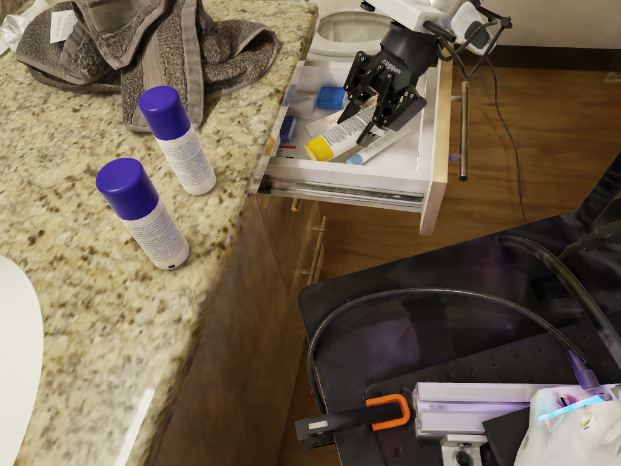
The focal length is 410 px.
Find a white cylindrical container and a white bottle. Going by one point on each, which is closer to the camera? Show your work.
White cylindrical container: pixel (200, 173), depth ≈ 42.5 cm
White bottle: pixel (169, 255), depth ≈ 37.9 cm
Depths: 37.9 < 42.5
Answer: white bottle
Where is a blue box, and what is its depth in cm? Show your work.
Position in the image: (335, 94)
Edge pixels: (317, 97), (344, 99)
Size in the image = √((344 − 317)² + (99 − 97)²) = 27 px
Real size ≈ 4.7 cm
Depth = focal length × real size ÷ size in the image = 410 × 4.7 ÷ 27 = 71.4 cm
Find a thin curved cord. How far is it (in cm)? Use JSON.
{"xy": [562, 340], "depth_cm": 35.8}
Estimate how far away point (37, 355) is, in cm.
47.2
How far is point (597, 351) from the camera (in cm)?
42.1
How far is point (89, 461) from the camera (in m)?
0.309
